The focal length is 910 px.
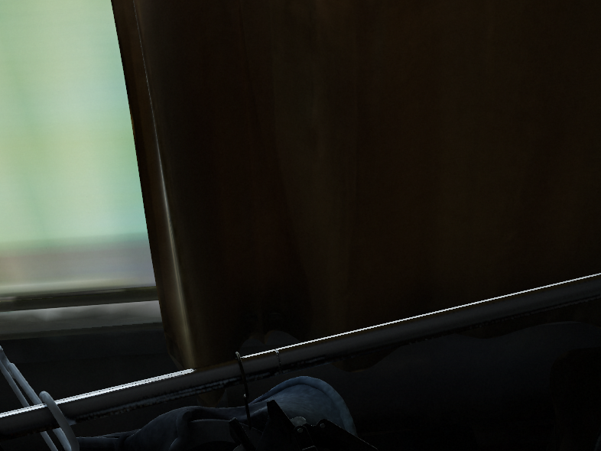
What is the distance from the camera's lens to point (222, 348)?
1796mm

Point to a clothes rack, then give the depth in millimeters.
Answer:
(331, 345), 777 millimeters

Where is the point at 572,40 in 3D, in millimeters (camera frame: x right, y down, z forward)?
(422, -287, 1422)

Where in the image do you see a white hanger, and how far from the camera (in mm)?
[67, 445], 805 mm

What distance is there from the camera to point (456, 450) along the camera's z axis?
204.3 cm

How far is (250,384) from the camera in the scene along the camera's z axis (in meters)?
2.24

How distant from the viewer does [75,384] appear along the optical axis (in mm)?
2185

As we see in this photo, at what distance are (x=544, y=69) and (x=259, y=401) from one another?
790 mm

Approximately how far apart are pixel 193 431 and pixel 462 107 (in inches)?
33.30

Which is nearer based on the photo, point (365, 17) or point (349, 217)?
point (365, 17)

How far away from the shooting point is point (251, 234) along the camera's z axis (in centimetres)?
171.8

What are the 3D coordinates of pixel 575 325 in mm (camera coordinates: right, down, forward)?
(652, 237, 2161)

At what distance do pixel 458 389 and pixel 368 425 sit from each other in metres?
0.27

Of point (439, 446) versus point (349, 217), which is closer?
point (349, 217)

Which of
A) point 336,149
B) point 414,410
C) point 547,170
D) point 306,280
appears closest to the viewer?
point 336,149

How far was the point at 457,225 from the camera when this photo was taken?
1.71m

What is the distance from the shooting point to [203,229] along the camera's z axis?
155.7 cm

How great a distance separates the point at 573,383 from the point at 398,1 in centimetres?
102.1

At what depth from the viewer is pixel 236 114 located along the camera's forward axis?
5.029ft
